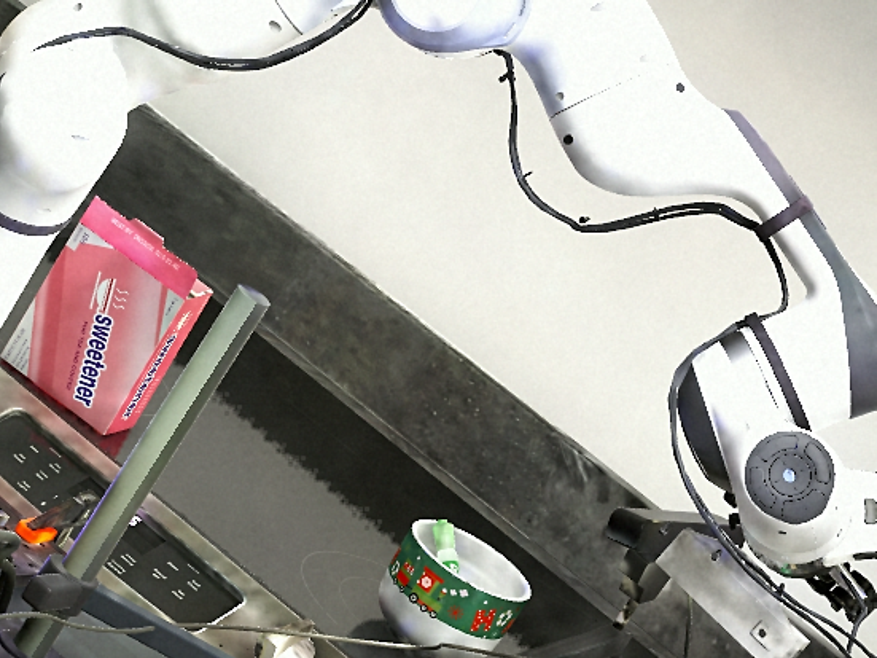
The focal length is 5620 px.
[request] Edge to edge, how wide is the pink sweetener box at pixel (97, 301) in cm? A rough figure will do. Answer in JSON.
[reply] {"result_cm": 14}
